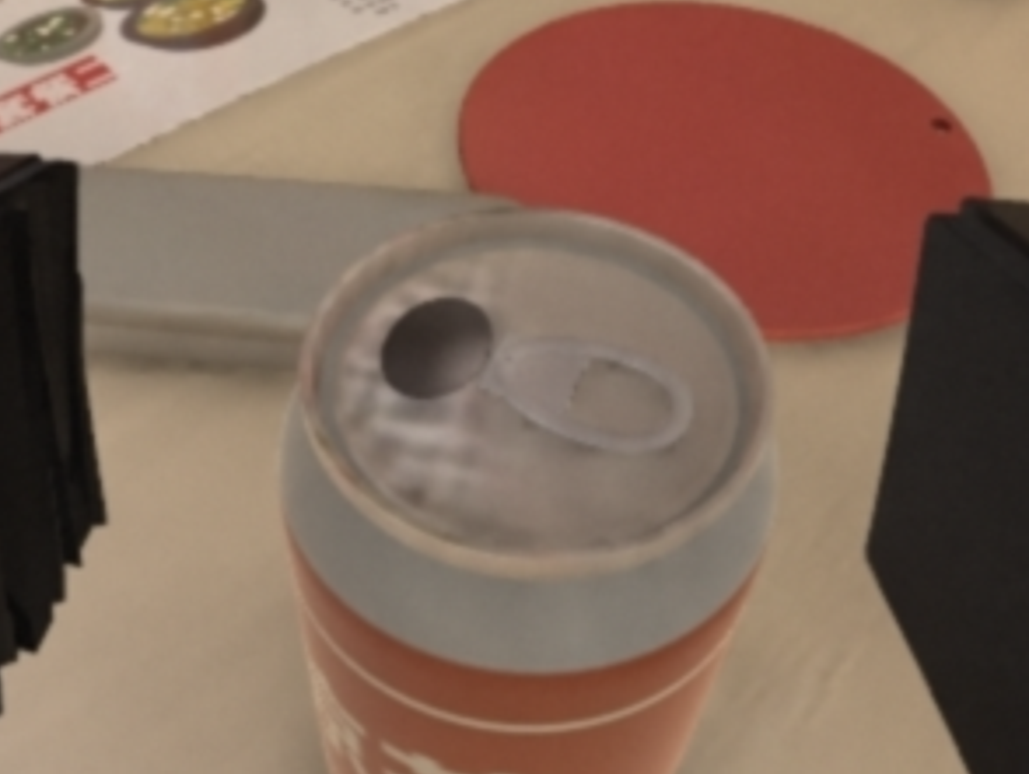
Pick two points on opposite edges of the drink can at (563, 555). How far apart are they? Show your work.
True size ≈ 5.7 cm
Endpoints: (287, 555), (762, 555)
Size in pixels = 762 - 287 = 475 px
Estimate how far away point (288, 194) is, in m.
0.317
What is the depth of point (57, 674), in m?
0.231
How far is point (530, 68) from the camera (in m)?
0.393
